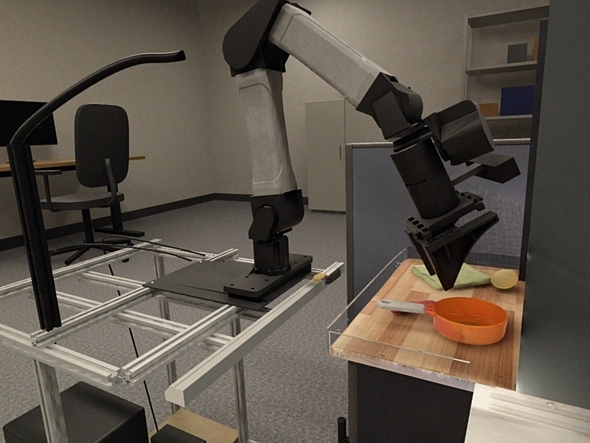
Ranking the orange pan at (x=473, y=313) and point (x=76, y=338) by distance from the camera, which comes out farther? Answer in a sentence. In this photo, of the orange pan at (x=473, y=313) and point (x=76, y=338), the more distant one is point (x=76, y=338).
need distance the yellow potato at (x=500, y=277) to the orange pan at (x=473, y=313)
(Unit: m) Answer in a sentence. The distance from the yellow potato at (x=500, y=277) to the orange pan at (x=473, y=313) is 0.121 m.
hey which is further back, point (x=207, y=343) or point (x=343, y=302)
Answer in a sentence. Between point (x=343, y=302) and point (x=207, y=343), the one that lies farther from the camera is point (x=343, y=302).
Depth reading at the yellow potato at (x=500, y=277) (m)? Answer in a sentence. The distance from the camera to the yellow potato at (x=500, y=277) is 0.637 m.
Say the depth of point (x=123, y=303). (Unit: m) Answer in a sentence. The scene depth at point (x=123, y=303) is 0.670 m.
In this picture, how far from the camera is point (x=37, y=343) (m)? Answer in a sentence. From the viewpoint of this photo, point (x=37, y=343) is 0.557 m away.
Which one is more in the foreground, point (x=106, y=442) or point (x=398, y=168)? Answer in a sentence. Checking point (x=106, y=442) against point (x=398, y=168), the one with less depth is point (x=398, y=168).
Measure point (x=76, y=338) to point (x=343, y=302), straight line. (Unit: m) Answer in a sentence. The distance of point (x=76, y=338) from point (x=343, y=302) is about 1.272 m.
